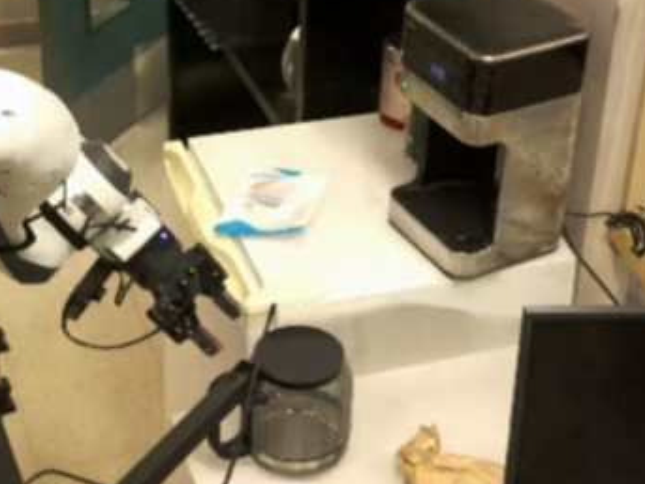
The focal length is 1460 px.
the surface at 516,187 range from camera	2.03 m.
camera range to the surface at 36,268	1.67 m.
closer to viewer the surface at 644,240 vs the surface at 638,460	The surface at 638,460.
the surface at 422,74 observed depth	2.01 m.
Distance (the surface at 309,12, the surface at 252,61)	0.56 m.
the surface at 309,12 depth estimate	2.35 m.
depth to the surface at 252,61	2.90 m.
